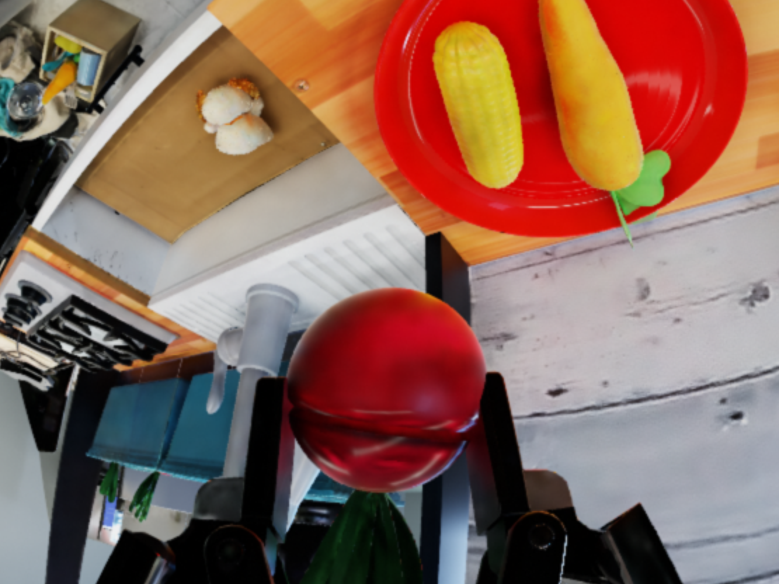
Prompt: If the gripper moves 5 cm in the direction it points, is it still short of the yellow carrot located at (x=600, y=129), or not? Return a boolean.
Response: true

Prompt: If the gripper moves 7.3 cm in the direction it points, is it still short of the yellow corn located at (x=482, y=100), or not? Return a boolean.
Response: true

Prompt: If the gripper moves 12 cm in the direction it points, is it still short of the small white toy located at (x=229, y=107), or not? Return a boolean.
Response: true

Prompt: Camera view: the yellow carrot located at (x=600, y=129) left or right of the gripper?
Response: right

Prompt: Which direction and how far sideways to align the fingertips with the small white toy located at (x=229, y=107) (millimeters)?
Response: left 100 mm

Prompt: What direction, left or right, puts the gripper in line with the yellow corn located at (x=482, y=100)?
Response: right

